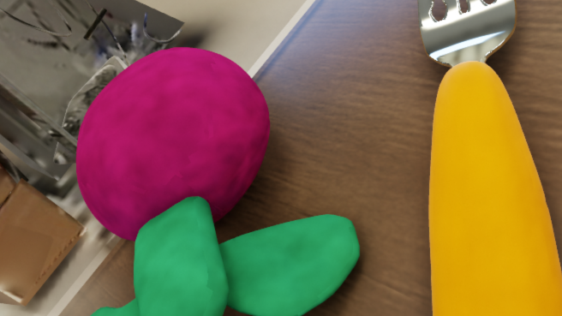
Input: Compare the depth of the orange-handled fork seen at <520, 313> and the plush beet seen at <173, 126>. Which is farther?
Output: The plush beet.
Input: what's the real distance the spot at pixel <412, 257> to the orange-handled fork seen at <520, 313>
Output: 36 mm.
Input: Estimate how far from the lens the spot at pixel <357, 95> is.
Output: 157 mm.
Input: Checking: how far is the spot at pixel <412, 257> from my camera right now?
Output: 114 mm.
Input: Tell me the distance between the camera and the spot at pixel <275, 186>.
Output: 151 mm.
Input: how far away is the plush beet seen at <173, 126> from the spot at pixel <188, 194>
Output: 17 mm.
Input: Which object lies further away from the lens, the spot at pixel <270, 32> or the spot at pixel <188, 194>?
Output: The spot at pixel <270, 32>.
